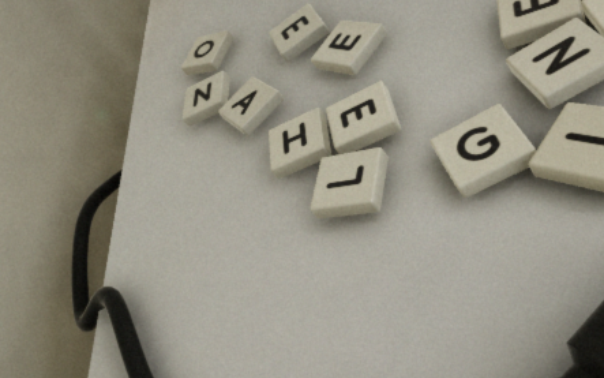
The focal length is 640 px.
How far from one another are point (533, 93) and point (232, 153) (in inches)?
3.85

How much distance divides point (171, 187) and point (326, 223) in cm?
7.4

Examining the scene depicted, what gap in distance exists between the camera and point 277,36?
25.1 centimetres

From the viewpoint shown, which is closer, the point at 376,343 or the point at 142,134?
the point at 376,343

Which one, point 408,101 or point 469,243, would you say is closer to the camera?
point 469,243

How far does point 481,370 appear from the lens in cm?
14.8

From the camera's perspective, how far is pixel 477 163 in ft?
0.558

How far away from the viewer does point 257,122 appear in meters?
0.231

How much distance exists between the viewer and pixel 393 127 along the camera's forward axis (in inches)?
7.67

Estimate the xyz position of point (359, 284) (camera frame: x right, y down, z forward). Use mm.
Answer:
(13, 24, 174)

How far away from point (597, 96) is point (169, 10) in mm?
222

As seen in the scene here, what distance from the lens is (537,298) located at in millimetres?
151

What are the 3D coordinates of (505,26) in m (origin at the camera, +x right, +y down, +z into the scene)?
(0.054, -0.045, 0.193)

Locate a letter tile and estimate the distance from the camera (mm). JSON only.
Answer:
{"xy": [212, 48], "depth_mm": 272}

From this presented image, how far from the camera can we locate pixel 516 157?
16.6cm

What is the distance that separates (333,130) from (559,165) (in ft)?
0.213

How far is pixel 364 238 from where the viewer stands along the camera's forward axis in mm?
182

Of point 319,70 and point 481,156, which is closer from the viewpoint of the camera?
point 481,156
